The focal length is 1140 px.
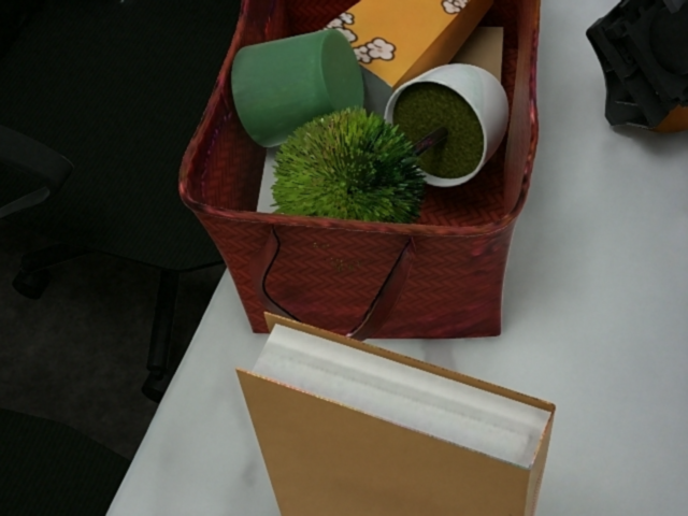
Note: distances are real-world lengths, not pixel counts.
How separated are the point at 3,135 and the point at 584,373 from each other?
64.9 cm

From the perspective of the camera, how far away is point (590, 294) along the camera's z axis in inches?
37.28

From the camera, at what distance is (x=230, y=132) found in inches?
35.52

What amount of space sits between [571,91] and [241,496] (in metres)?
0.489

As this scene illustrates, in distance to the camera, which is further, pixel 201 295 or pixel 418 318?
pixel 201 295

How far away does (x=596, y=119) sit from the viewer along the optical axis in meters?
1.050

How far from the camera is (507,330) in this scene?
0.933 meters

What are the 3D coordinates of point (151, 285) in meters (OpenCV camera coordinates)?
(-0.309, 0.044, 1.829)

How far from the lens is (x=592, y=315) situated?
3.069 feet

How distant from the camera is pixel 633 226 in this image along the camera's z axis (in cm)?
98.2

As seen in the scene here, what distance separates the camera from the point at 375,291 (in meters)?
0.880

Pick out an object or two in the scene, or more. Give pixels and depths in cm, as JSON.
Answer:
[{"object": "green spiky potted plant", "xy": [396, 163], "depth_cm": 84.3}]

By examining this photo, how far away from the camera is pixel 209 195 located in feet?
2.854

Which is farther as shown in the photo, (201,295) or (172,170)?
(201,295)

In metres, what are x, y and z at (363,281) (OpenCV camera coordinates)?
(0.015, 0.018, 0.868)

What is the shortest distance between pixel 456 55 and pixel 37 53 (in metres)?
0.726

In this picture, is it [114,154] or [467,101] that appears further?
[114,154]

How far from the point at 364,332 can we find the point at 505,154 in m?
0.300
